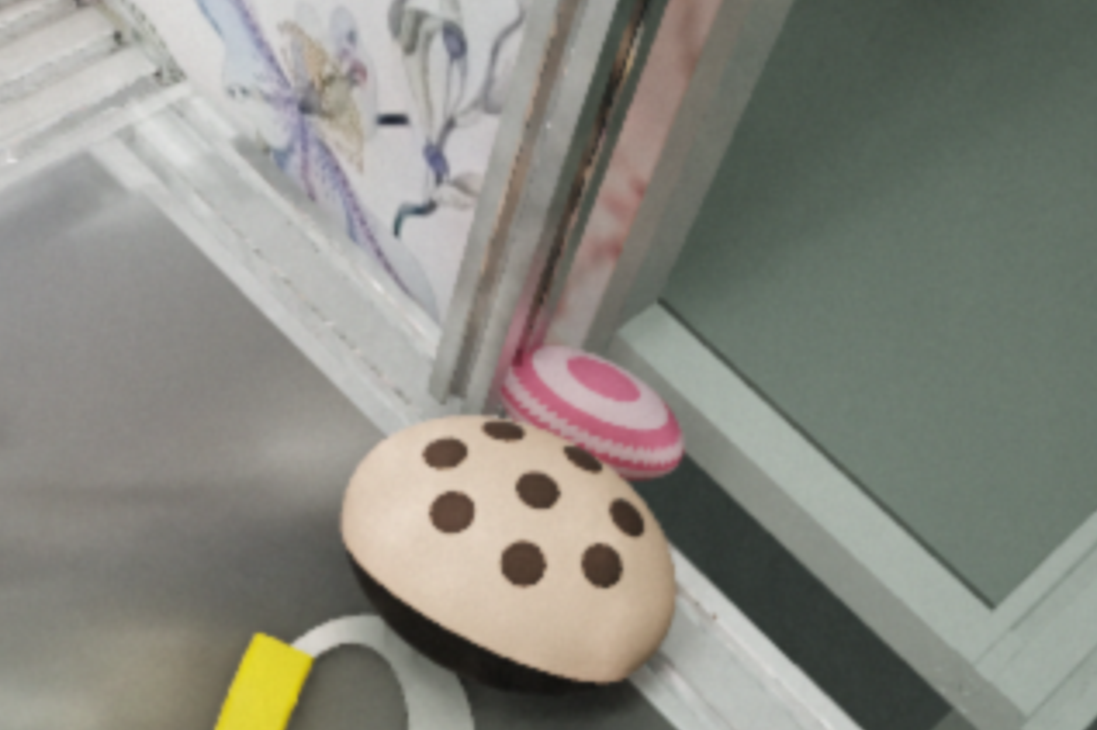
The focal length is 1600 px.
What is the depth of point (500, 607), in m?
0.56
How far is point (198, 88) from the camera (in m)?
0.73
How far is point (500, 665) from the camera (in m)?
0.57
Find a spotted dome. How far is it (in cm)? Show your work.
Position in the image: (475, 586)
Edge pixels: (343, 510), (660, 526)
Size in pixels = sqrt((660 - 343)^2 + (526 - 510)^2) = 317 px
Physical size: about 11.7 cm
Distance = focal length * physical size / size in pixels = 1600 * 11.7 / 317 = 59.1 cm
